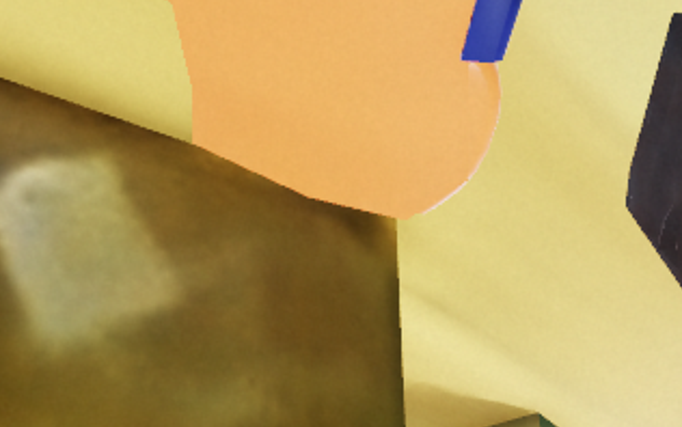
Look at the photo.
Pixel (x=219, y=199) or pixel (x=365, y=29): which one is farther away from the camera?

pixel (x=219, y=199)

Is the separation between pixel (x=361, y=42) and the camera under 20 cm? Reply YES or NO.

YES

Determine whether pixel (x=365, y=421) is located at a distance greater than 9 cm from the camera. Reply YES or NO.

YES

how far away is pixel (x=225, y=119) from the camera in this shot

about 9.5 cm

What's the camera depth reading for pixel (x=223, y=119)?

about 9.5 cm

